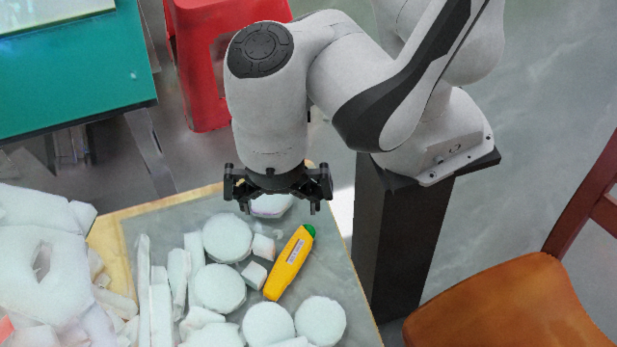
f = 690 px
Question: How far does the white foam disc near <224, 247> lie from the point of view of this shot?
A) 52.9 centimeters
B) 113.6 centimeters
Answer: B

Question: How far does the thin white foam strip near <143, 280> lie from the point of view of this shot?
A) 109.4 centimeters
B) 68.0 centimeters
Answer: A

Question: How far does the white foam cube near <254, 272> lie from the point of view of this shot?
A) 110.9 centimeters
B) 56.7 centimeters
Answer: A

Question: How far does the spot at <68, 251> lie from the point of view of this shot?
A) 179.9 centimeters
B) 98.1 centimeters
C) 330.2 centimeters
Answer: B

